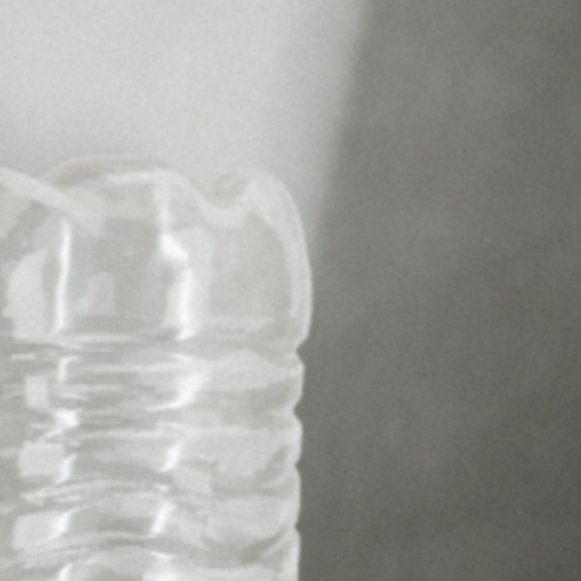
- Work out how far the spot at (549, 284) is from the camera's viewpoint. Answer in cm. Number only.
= 28.7
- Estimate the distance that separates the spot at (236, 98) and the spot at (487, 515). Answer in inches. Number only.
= 4.2
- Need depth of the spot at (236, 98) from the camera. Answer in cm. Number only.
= 24.9
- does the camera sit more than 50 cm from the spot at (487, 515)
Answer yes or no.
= no
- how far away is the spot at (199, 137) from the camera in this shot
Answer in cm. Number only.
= 24.5
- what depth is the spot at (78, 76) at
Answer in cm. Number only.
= 23.3
